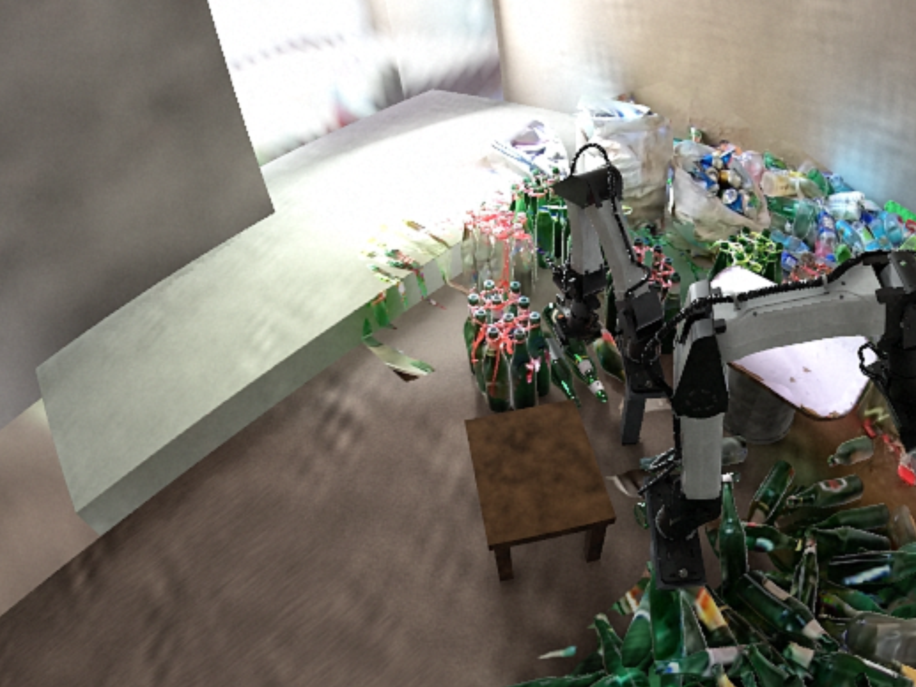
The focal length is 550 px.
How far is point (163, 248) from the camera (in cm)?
192.2
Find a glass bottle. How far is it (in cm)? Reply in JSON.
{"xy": [865, 627], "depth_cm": 68.2}
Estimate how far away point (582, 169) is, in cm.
194.4
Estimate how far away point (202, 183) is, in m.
1.924
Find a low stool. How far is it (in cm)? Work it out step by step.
Location: (560, 494)
Edge pixels: (480, 501), (602, 477)
Size in the image = √((602 - 480)² + (501 - 477)²) = 124 px
Physical size ≈ 23.8 cm
Distance from the camera = focal length × physical size / size in the image = 550 × 23.8 / 124 = 105.6 cm
